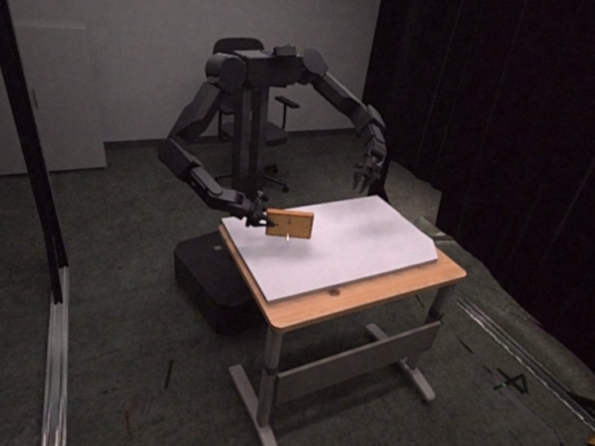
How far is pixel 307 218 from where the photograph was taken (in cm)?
148.2

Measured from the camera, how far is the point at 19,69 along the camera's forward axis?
5.828 feet

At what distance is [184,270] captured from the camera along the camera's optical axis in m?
2.19

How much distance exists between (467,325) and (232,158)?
1.61 meters

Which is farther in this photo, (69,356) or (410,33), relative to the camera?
(410,33)

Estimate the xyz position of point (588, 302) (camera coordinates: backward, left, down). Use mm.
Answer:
(-2181, -1536, 422)

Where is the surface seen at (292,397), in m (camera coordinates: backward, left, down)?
(-1.493, 0.018, 0.633)

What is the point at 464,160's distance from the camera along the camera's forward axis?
287.5 cm

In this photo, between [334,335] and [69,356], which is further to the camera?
[334,335]

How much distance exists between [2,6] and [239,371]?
1.80 metres

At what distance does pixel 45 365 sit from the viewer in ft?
6.06

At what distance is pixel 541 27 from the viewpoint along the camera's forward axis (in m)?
2.25

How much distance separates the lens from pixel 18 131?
6.215ft

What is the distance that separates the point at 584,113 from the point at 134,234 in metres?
2.69

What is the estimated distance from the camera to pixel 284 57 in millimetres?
1565

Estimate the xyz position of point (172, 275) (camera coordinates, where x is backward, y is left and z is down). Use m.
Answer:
(-2.444, 0.743, 0.312)

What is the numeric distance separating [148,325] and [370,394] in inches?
45.32

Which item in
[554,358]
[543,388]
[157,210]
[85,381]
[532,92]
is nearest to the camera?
[85,381]

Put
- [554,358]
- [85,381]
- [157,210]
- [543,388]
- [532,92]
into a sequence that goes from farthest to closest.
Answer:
[157,210] > [532,92] > [554,358] > [543,388] > [85,381]

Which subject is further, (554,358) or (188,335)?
(554,358)

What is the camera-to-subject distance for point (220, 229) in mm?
1647

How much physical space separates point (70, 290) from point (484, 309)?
2.38 metres

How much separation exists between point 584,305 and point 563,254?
289 mm
